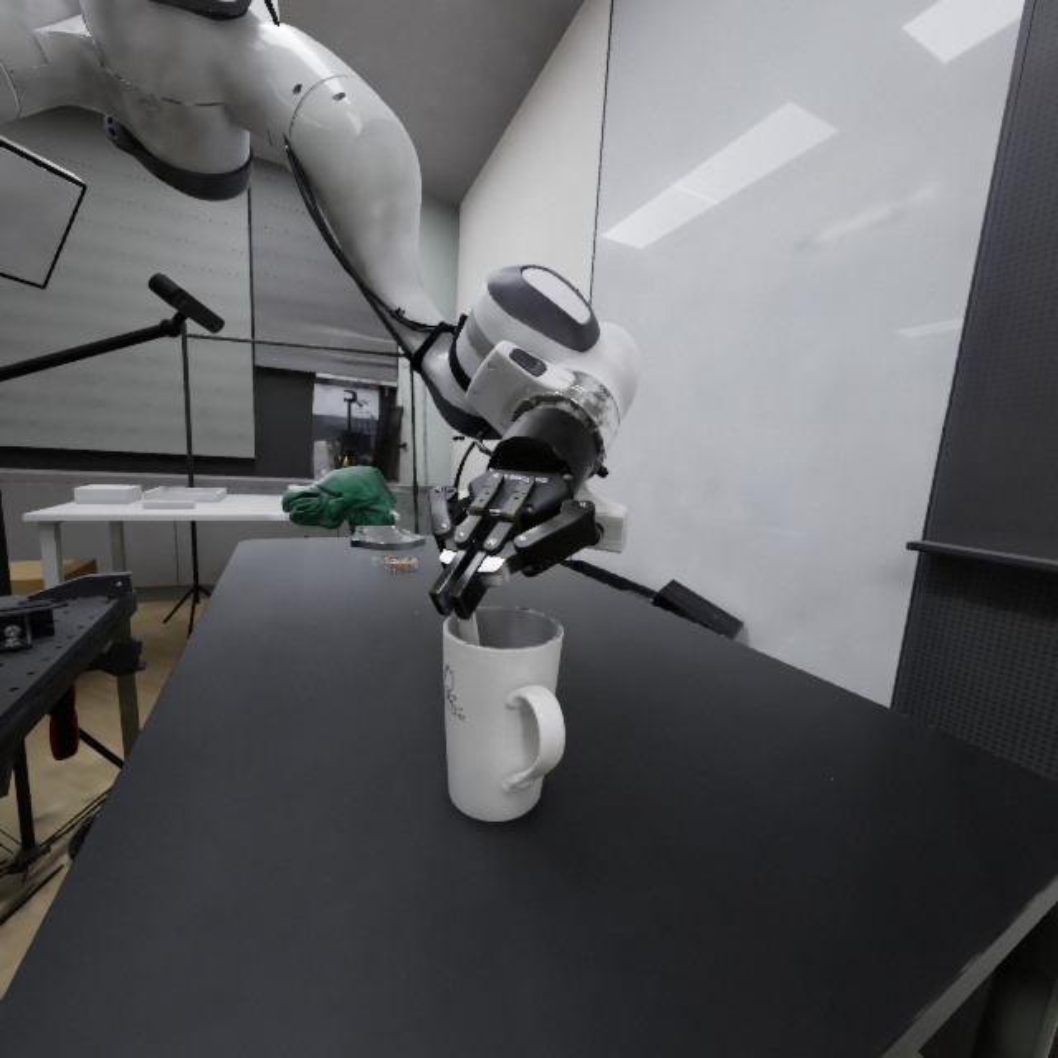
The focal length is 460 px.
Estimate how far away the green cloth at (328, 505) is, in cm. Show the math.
Real size ≈ 46.9 cm
Edge pixels: (289, 515), (391, 491)
Apparent size = √((391 - 289)² + (515 - 491)²) = 105 px
Depth = focal length · real size / apparent size = 460 · 46.9 / 105 = 205.5 cm
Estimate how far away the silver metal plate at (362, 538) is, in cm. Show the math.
Real size ≈ 18.6 cm
Edge pixels: (352, 538), (426, 538)
Apparent size = 426 - 352 = 74 px
Depth = focal length · real size / apparent size = 460 · 18.6 / 74 = 115.6 cm
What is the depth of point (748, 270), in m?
1.120
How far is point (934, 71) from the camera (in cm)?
78.2
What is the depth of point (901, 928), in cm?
25.6
